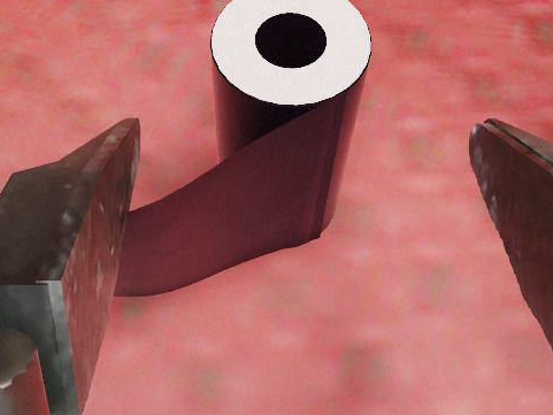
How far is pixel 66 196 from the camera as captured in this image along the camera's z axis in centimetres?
9.3

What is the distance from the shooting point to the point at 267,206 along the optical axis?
15.3 cm

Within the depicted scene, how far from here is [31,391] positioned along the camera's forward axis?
0.239ft

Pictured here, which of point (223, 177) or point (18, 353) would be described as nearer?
point (18, 353)

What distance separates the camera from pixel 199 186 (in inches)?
4.90

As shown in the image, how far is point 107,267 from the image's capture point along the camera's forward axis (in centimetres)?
10.3

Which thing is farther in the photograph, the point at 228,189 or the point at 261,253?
the point at 261,253

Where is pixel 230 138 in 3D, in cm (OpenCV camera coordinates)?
(-0.9, -1.4, 14.5)

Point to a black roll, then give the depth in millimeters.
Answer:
[292, 55], 148 millimeters

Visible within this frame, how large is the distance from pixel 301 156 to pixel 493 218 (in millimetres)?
37

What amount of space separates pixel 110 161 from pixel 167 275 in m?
0.058

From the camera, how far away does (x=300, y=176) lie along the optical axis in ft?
0.486

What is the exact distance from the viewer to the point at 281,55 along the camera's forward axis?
148 mm

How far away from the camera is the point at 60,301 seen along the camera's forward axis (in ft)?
0.256

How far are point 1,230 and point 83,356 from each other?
0.059ft

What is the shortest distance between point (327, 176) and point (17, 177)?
72mm

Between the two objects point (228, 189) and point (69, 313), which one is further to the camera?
point (228, 189)

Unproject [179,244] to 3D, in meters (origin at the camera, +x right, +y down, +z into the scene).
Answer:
(-0.019, 0.007, 0.144)
